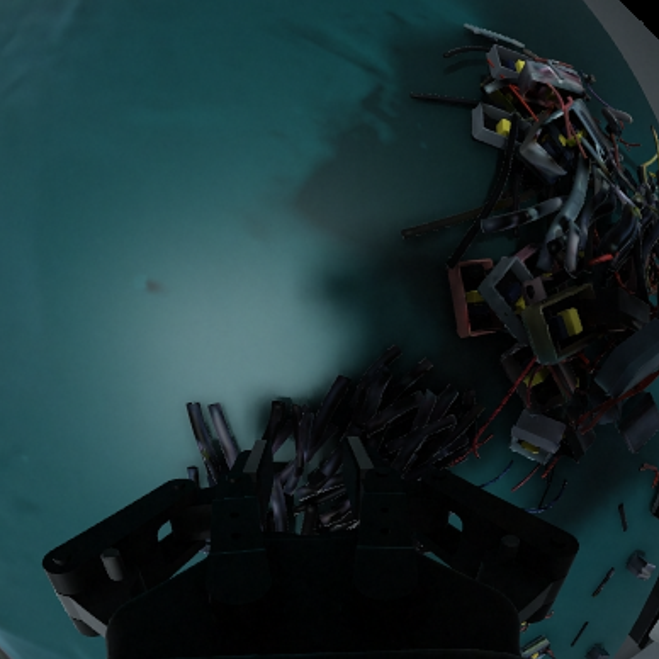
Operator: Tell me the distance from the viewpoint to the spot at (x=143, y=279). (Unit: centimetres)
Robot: approximately 19.0 centimetres
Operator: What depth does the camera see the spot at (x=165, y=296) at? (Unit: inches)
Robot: approximately 7.5 inches
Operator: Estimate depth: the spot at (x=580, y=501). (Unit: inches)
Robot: approximately 8.5 inches
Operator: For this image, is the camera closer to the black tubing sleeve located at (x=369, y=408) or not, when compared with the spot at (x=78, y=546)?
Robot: no
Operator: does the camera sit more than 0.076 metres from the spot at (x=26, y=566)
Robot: yes
